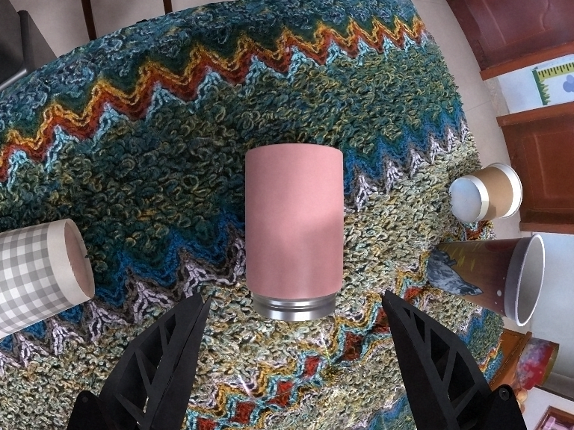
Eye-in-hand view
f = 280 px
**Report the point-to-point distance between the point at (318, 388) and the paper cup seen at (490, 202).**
26.8 cm

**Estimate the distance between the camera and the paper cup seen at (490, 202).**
25.4 cm

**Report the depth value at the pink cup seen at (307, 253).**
15.7 cm

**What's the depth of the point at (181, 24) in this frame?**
18.6 cm

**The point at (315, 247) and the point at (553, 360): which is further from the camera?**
the point at (553, 360)

